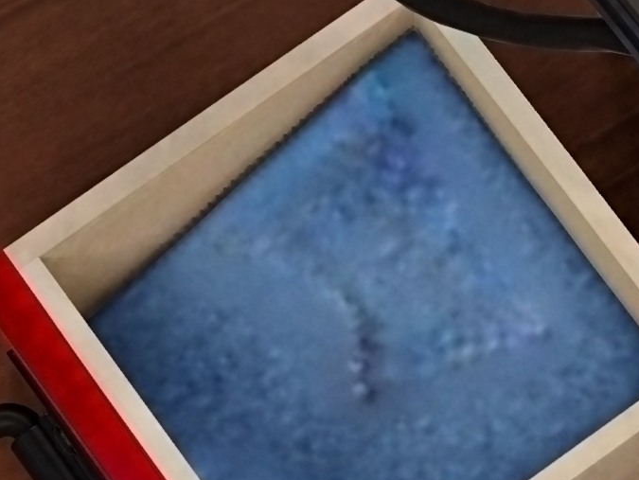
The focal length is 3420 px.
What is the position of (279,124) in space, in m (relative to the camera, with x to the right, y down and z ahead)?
(-0.009, -0.026, 0.781)

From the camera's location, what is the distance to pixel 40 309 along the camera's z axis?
74.6 centimetres

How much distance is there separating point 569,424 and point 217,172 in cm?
9.9

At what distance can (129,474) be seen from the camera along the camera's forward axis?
736 mm

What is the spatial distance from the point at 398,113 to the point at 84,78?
0.10 m

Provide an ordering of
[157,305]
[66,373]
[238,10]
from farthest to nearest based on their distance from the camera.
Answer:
1. [238,10]
2. [157,305]
3. [66,373]

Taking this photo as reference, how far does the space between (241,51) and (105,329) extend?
0.289 feet

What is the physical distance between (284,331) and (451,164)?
0.06 m

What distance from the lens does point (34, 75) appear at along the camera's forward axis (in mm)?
849

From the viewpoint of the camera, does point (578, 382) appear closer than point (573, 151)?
Yes

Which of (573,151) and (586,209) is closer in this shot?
(586,209)

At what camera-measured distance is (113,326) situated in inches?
31.54

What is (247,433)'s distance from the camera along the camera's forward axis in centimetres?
78.4

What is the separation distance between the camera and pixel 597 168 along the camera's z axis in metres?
0.84

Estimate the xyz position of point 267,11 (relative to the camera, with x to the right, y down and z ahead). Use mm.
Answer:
(-13, -57, 851)

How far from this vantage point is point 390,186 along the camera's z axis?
0.78 metres

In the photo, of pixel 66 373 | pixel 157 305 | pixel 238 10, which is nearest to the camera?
pixel 66 373

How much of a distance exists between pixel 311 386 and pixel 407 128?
0.210ft

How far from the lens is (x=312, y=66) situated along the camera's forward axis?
758mm

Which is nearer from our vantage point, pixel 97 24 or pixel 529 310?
pixel 529 310

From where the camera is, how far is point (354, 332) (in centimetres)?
78.8

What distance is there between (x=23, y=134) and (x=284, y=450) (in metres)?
0.12

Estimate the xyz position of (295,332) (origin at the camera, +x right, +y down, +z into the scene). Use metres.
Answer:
(-0.005, 0.021, 0.792)
